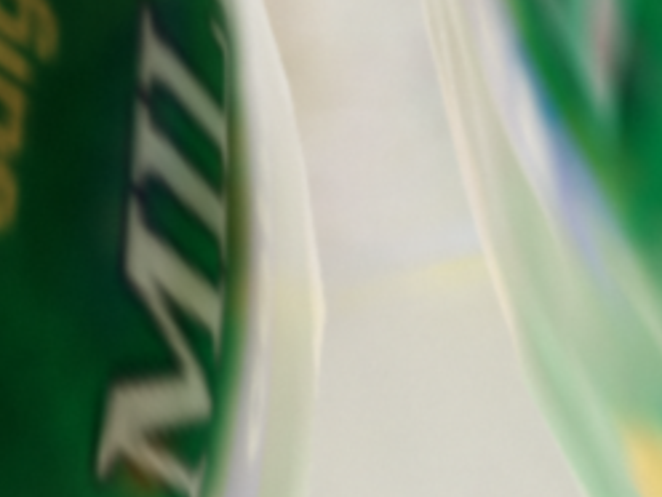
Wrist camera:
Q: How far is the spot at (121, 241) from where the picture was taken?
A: Close to 118mm.
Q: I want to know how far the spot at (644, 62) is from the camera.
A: It's 110mm away.
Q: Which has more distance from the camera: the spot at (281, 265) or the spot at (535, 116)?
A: The spot at (281, 265) is the farther one.
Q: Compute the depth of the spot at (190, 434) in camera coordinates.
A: Looks like 126mm.
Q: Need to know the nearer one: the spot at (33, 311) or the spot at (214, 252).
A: That would be the spot at (33, 311).
